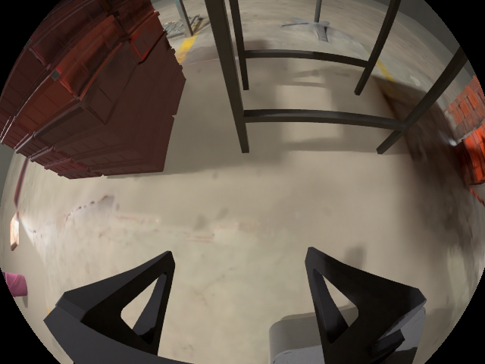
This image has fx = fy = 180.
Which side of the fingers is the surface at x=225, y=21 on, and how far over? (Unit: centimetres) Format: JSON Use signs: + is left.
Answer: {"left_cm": 2.8}
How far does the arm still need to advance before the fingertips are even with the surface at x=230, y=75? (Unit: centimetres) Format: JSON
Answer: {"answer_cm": 32.7}
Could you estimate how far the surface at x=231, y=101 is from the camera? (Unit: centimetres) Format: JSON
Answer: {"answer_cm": 43.8}
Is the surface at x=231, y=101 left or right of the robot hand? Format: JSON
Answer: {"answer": "left"}
